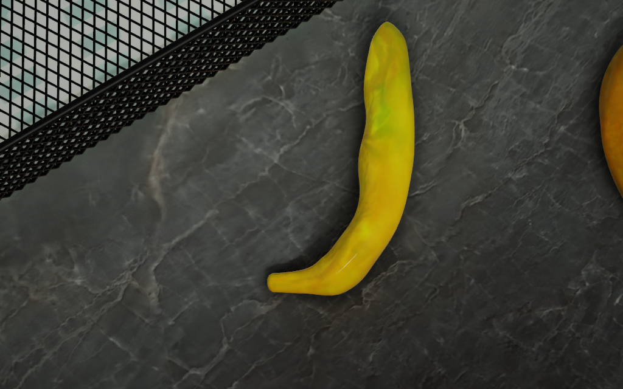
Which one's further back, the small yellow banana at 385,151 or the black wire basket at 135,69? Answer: The small yellow banana.
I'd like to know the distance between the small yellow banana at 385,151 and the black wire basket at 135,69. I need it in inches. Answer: About 15.8 inches.
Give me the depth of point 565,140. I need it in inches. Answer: About 46.0 inches.
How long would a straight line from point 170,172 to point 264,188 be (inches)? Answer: About 2.5 inches.
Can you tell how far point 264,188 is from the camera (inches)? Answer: About 46.0 inches.
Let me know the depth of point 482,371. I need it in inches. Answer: About 44.4 inches.
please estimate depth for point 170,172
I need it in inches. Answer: About 46.2 inches.
